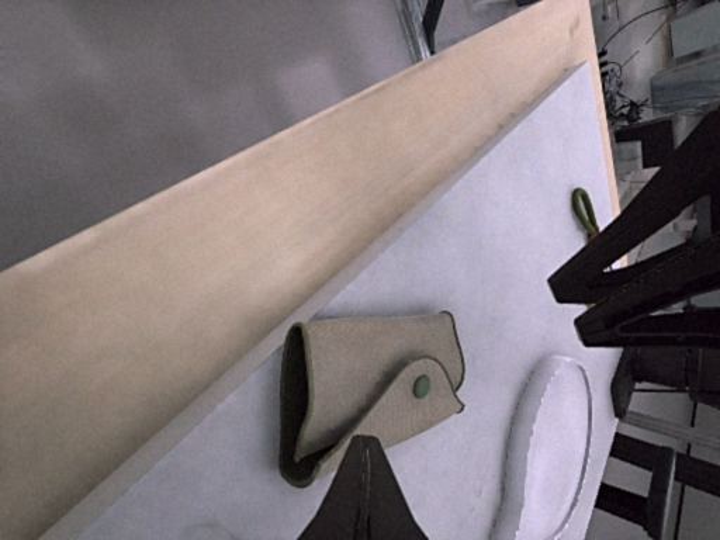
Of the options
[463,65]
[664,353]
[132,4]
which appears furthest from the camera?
[132,4]

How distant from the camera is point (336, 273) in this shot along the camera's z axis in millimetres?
187

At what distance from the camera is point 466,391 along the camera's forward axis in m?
0.239

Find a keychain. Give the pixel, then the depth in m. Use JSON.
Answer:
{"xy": [589, 225], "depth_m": 0.376}

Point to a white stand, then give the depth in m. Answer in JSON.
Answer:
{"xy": [566, 431], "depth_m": 0.333}

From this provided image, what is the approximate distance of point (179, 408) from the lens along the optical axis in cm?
13.7

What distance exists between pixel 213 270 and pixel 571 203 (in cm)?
37.3

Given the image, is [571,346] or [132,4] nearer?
[571,346]

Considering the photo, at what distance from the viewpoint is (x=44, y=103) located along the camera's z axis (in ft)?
1.811

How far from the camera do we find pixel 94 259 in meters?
0.118

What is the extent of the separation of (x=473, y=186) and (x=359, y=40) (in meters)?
0.967

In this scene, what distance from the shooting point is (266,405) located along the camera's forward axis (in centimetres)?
14.1

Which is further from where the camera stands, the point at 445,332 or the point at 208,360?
the point at 445,332

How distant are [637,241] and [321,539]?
140 mm

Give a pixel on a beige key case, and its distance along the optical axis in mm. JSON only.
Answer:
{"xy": [357, 356], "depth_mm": 141}

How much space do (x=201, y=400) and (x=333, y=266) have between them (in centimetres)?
9.0

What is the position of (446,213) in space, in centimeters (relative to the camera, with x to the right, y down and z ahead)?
(5.7, -3.8, 21.8)

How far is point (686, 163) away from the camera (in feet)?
0.376

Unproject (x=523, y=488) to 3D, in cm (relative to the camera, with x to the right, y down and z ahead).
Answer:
(13.3, 17.7, 26.7)

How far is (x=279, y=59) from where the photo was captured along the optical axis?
2.679ft
